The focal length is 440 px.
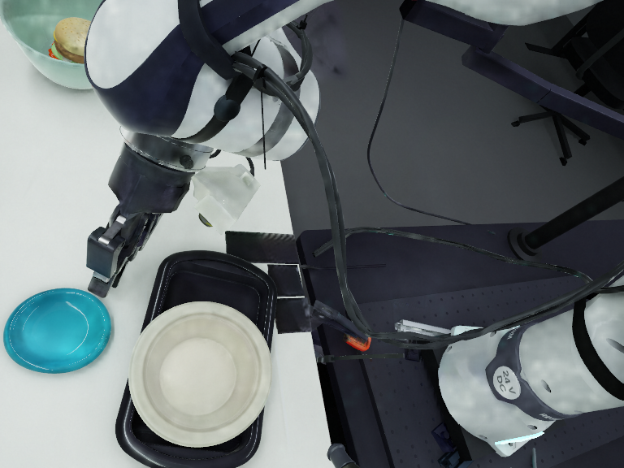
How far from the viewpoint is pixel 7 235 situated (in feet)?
1.699

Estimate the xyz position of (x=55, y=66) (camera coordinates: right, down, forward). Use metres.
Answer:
(-0.329, -0.215, 0.569)

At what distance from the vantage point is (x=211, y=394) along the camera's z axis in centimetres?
51.9

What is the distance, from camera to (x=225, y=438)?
470 mm

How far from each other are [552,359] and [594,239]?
28.80 inches

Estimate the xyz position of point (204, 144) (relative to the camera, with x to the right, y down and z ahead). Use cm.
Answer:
(-8.2, -6.8, 33.6)

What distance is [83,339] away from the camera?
49.5 centimetres

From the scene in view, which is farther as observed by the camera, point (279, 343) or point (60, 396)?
point (279, 343)

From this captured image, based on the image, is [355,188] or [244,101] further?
[355,188]

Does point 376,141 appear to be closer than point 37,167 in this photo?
No

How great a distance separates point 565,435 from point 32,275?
831mm

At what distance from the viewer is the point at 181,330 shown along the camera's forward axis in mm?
527

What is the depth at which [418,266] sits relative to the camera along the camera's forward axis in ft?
2.656

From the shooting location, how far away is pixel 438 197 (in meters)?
2.057

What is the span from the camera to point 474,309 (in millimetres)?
797

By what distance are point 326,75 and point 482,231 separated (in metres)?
1.478

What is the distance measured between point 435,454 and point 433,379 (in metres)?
0.103
